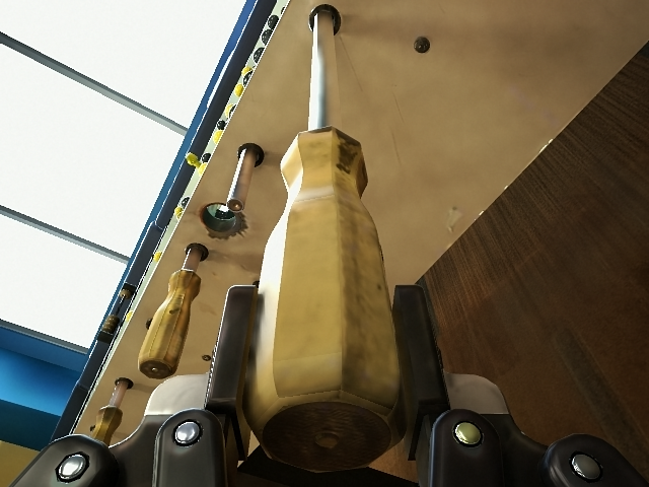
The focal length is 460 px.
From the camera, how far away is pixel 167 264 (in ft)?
1.869

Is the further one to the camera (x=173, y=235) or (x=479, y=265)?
(x=479, y=265)

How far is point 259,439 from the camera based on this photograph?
0.096 metres

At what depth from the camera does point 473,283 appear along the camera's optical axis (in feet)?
4.565

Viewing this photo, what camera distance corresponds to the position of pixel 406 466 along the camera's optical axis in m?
1.312

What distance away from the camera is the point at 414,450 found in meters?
0.100

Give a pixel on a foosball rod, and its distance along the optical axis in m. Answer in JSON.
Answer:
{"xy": [182, 290], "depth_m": 0.487}

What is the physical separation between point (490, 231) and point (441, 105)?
3.462 feet

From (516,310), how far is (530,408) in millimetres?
254

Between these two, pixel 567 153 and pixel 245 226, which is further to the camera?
pixel 567 153

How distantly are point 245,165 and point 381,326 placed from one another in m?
0.365

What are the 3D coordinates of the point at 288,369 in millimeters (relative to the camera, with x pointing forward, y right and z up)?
(90, -7, -25)

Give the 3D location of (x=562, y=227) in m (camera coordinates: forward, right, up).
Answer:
(1.174, 0.604, 0.040)

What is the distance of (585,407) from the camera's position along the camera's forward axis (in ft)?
3.025

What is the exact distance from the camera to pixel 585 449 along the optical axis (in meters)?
0.079

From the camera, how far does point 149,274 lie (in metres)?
1.190

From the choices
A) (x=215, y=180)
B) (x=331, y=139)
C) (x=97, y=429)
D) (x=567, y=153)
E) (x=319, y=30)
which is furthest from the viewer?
(x=567, y=153)

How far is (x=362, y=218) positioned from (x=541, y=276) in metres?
1.166
